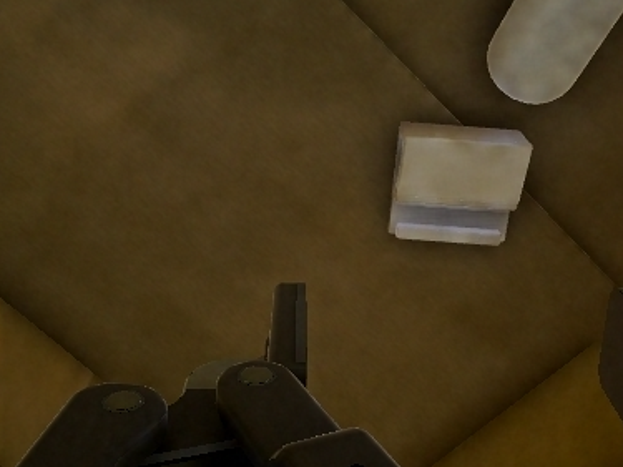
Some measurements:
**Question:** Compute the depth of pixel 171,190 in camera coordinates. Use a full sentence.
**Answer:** The range from the camera to pixel 171,190 is 12.1 in.

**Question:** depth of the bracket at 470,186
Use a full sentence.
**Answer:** The image puts the bracket at 470,186 at a depth of 11.2 in.

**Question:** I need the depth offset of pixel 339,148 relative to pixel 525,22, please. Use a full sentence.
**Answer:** The depth of pixel 339,148 exceeds that of pixel 525,22 by 1.7 in.

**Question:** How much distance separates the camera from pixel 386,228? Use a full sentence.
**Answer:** From the lens, pixel 386,228 is about 12.2 in away.

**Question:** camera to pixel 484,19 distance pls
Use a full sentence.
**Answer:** The range from the camera to pixel 484,19 is 11.1 in.

